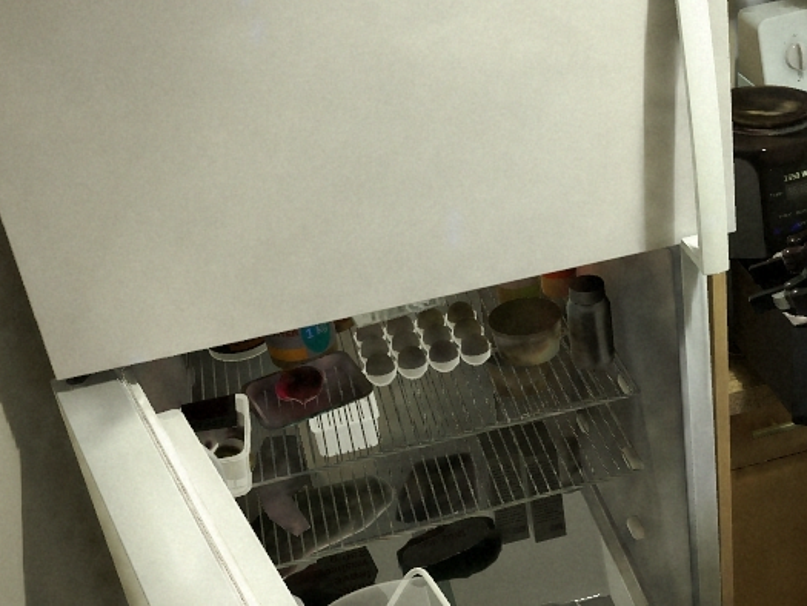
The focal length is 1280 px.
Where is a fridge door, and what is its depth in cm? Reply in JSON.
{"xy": [188, 500], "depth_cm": 117.9}
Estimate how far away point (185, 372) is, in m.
2.05
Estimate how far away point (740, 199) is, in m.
1.70
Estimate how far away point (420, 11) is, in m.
1.26
